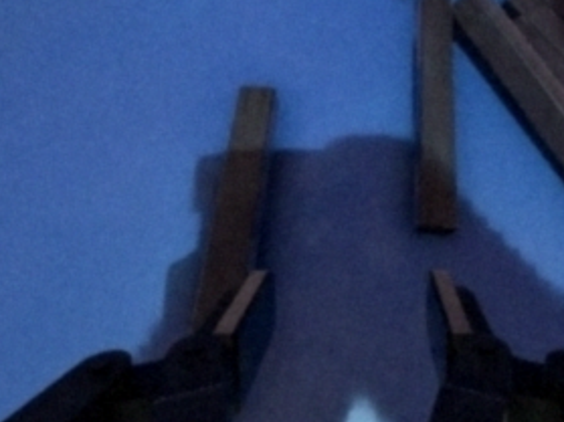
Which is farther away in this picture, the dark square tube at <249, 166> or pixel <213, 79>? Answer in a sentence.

In terms of distance to the camera, between the dark square tube at <249, 166> and pixel <213, 79> the larger belongs to pixel <213, 79>.

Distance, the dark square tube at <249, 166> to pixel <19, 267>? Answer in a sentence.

The distance separating the dark square tube at <249, 166> and pixel <19, 267> is roughly 12.9 cm.

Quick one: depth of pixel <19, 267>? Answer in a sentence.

Relative to the camera, pixel <19, 267> sits at a depth of 26.6 cm.

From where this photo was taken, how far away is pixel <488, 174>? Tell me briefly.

Pixel <488, 174> sits 23.4 cm from the camera.

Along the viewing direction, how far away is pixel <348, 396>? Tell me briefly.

The z-distance from the camera to pixel <348, 396> is 22.3 cm.

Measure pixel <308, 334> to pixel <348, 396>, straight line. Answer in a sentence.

The vector from pixel <308, 334> to pixel <348, 396> has a length of 3.4 cm.

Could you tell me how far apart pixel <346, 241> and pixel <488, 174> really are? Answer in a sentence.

Measured point to point, pixel <346, 241> and pixel <488, 174> are 9.5 cm apart.

